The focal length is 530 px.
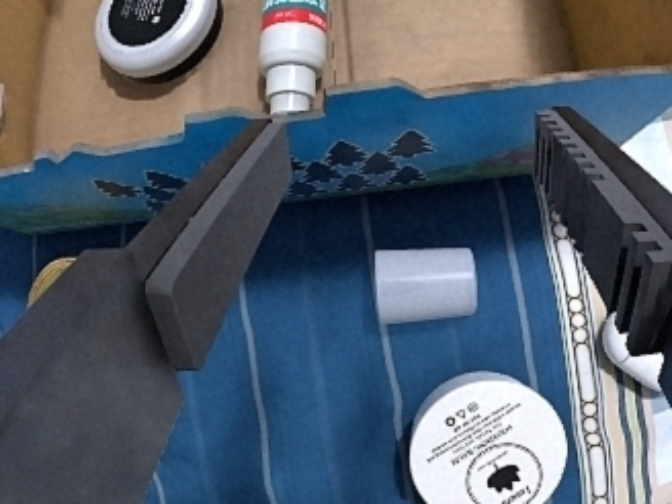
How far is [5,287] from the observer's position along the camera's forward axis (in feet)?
0.960

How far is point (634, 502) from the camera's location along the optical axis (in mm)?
226

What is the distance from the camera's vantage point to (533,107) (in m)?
0.160

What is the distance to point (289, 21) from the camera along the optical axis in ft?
0.773

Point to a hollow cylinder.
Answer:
[412, 273]

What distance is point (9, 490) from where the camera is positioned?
2.8 centimetres

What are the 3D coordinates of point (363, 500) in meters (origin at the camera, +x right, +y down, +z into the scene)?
(0.011, 0.127, 0.249)

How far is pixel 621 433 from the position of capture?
9.11 inches

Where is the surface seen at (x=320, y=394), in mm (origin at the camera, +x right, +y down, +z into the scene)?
(-9, 71, 258)

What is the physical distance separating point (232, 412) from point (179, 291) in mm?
230

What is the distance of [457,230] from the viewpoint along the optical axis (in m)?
0.255

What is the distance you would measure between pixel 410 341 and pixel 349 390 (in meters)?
0.039

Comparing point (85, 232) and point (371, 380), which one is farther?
point (85, 232)

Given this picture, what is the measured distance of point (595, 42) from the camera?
0.711 ft

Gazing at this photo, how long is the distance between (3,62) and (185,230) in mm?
295

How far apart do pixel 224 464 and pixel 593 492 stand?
0.192 meters
